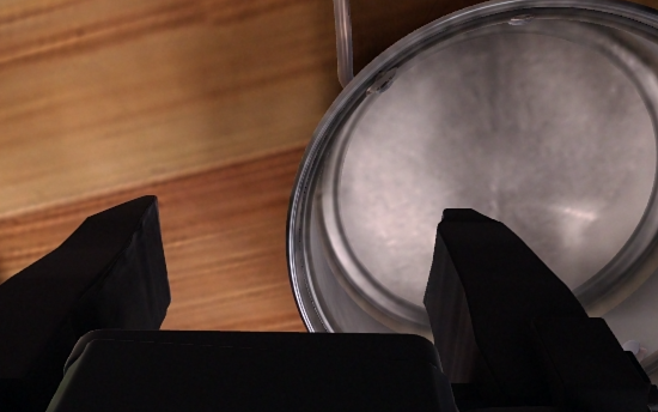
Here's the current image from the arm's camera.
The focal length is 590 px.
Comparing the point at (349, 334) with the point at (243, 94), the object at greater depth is the point at (243, 94).
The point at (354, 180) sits 141 mm from the camera.
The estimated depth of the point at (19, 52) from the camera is 129 mm.
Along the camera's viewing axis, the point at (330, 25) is 126 mm out.
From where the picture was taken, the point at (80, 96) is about 134 mm away.
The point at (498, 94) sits 131 mm from the camera.
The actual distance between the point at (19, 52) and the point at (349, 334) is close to 119 mm.
